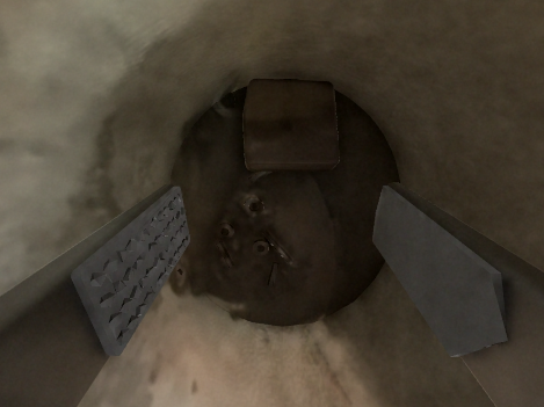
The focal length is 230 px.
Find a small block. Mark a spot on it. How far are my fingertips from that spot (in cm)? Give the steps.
Where the fingertips would meet: at (280, 214), depth ≈ 9.3 cm
Small block: at (275, 138), depth ≈ 15.0 cm
Forward = object depth - fingertip depth = 15.0 - 9.3 = 5.7 cm
Right of the fingertips ≈ -0.2 cm
Down from the fingertips ≈ -4.7 cm
Distance = sqrt(forward^2 + right^2 + down^2) = sqrt(5.7^2 + (-0.2)^2 + (-4.7)^2) = 7.4 cm
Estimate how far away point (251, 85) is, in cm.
15.3
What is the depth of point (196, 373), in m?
0.12
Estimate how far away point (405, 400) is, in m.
0.11
